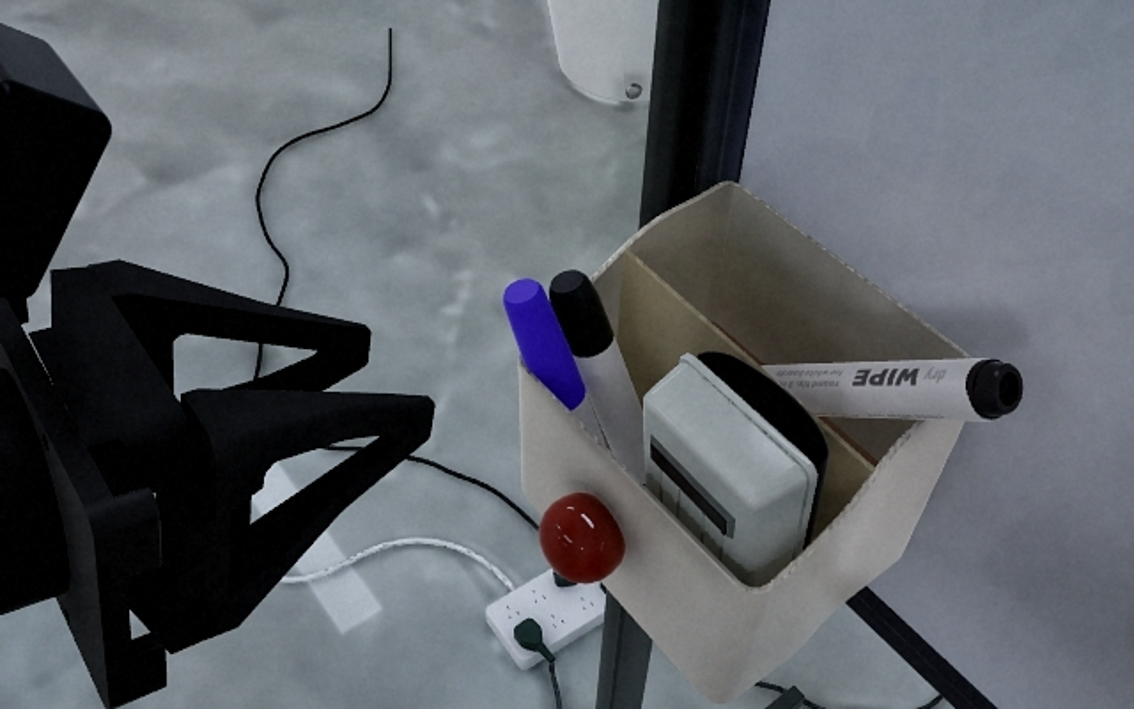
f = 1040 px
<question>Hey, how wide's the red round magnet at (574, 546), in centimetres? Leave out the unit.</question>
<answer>3.0</answer>
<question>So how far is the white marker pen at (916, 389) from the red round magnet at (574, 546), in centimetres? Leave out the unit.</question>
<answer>11.7</answer>
